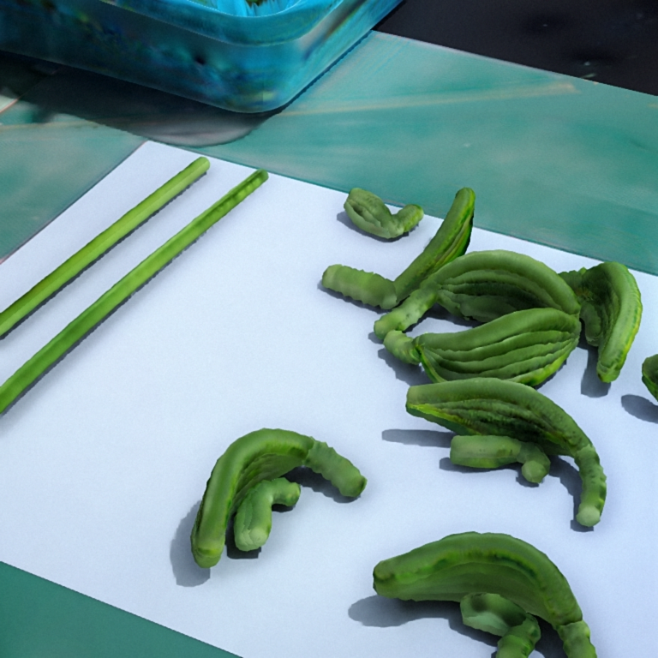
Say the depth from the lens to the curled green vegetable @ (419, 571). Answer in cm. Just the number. 46.6
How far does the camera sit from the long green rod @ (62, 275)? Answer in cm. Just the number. 60.1
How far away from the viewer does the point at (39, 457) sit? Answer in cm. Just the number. 53.7
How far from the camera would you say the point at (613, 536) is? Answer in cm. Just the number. 50.3
